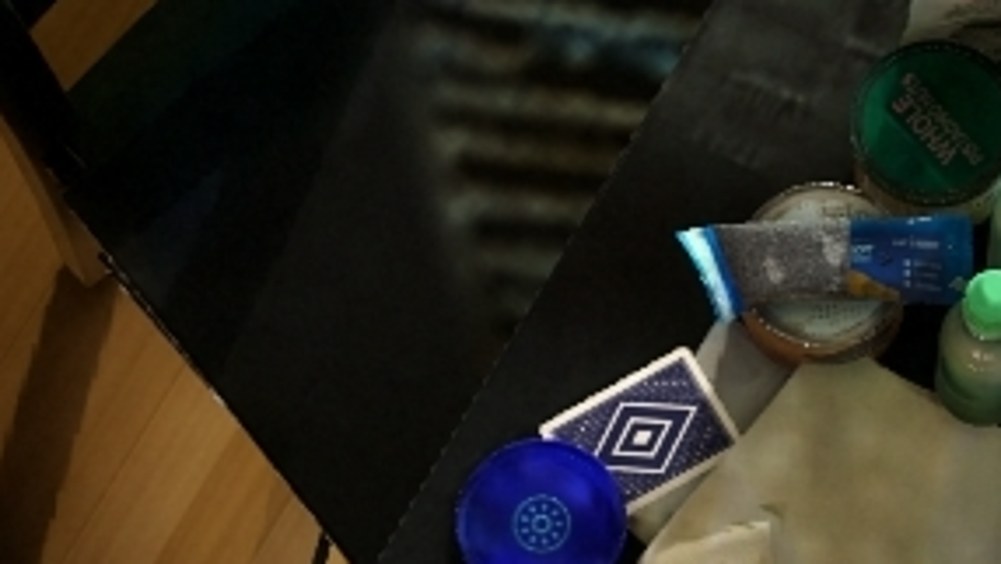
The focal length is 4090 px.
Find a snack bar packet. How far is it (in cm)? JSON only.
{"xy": [841, 271], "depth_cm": 204.7}
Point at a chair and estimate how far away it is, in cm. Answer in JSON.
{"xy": [334, 78], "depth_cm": 249.6}
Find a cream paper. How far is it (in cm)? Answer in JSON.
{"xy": [901, 544], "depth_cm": 206.5}
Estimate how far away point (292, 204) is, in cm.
247.6
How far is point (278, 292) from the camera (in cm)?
246.2
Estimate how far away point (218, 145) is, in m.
2.494
